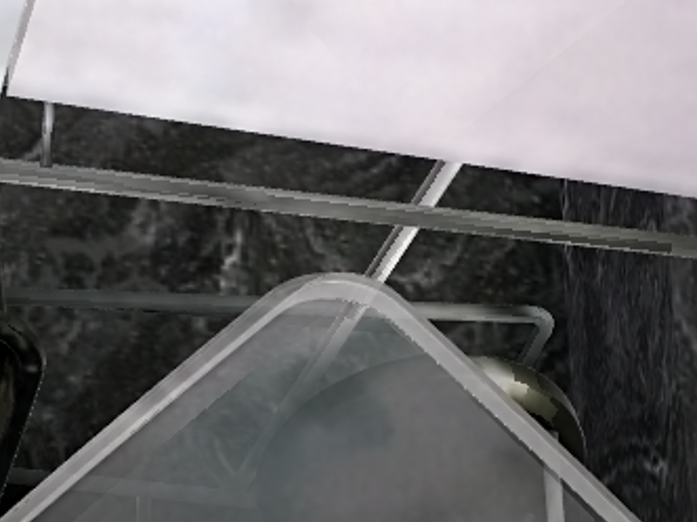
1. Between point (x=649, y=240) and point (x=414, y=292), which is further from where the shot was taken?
point (x=414, y=292)
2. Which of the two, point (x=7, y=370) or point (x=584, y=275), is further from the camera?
point (x=584, y=275)
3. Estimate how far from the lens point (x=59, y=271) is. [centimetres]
94.3
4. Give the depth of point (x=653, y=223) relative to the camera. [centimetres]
91.8
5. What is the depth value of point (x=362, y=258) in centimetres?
98.5
